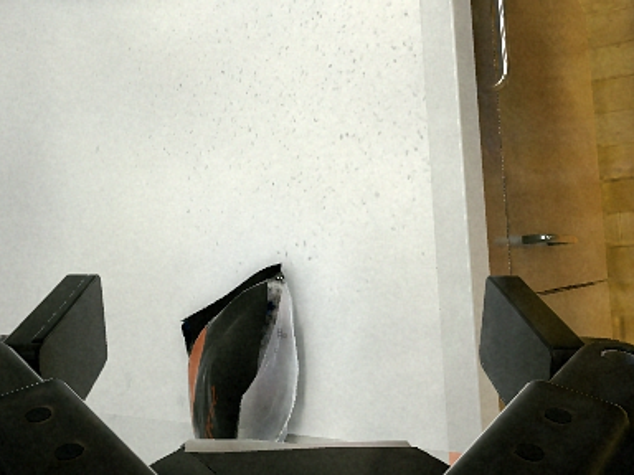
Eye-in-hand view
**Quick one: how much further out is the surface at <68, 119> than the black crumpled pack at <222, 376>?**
around 18.2cm

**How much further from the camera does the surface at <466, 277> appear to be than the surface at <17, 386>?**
around 28.8cm

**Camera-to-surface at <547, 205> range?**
around 70.1cm

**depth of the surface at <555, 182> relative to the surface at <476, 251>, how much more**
around 36.1cm

